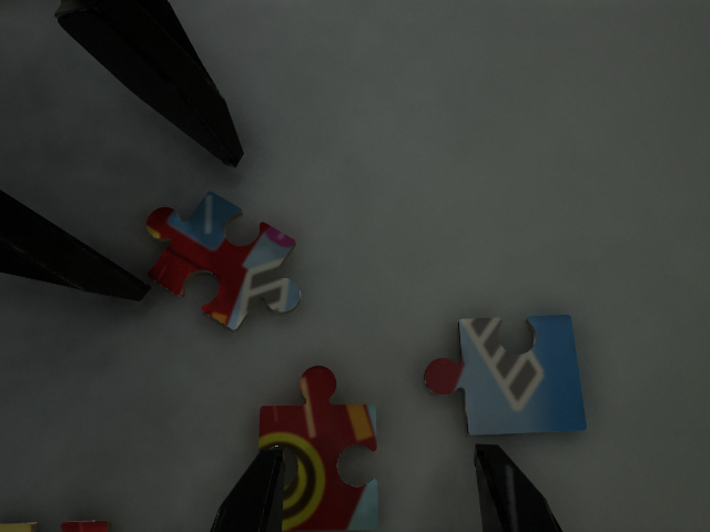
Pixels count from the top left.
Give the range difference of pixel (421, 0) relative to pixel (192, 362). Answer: Pixel (421, 0) is farther by 3.2cm.
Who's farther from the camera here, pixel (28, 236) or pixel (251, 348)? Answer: Pixel (251, 348) is further.
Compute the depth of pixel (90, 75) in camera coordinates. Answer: It's roughly 18.9cm from the lens.
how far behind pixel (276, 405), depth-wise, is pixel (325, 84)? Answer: 2.8cm, approximately.
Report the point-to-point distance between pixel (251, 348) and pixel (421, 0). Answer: ~12.2cm
